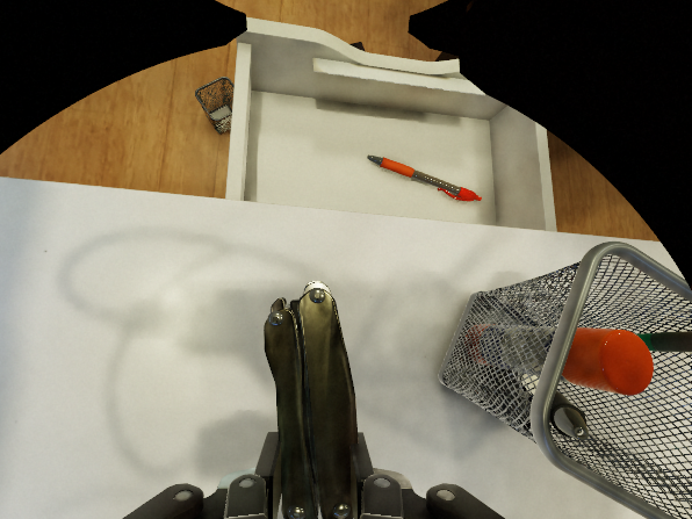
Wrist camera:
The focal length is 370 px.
TCP advance needed to reach the grey pen seen at 437,182 (metres)	0.251
the grey pen seen at 437,182 left-right relation to gripper	right
Own-frame vertical gripper shift toward the grey pen seen at 437,182	up
